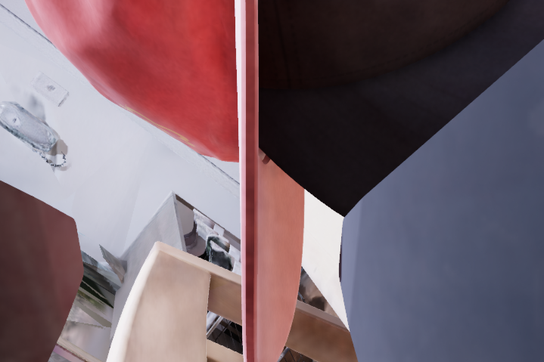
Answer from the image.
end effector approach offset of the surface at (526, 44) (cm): 9
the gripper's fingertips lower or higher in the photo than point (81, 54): lower
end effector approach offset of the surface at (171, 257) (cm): 34
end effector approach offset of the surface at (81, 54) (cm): 8
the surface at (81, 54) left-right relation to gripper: left
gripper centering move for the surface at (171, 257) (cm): 6 left / 26 down
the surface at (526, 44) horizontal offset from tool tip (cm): 9 right
